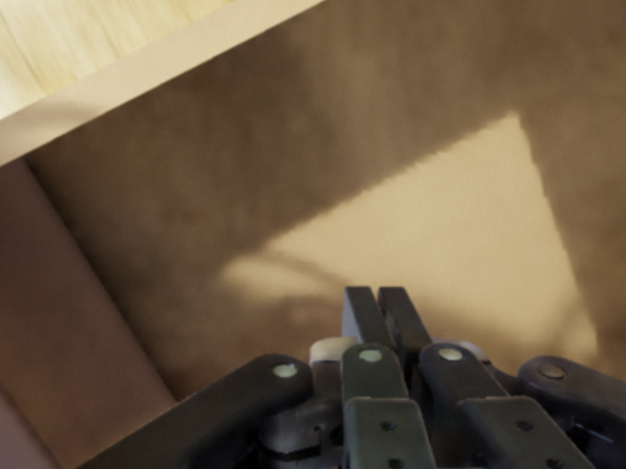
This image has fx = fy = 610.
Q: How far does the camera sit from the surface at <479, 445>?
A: About 9.9 cm.
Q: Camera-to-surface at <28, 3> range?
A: Roughly 96.5 cm from the viewpoint.
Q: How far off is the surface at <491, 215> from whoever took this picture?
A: 34.9 cm from the camera.
